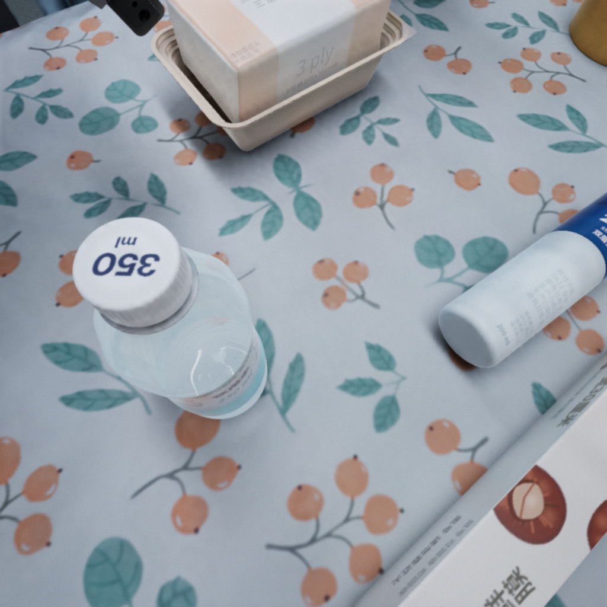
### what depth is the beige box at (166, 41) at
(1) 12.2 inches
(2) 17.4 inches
1

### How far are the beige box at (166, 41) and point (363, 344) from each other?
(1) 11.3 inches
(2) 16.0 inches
1

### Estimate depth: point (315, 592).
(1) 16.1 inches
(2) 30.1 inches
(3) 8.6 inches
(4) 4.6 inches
3

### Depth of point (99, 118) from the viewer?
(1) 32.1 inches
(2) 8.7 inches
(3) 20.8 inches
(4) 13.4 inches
4

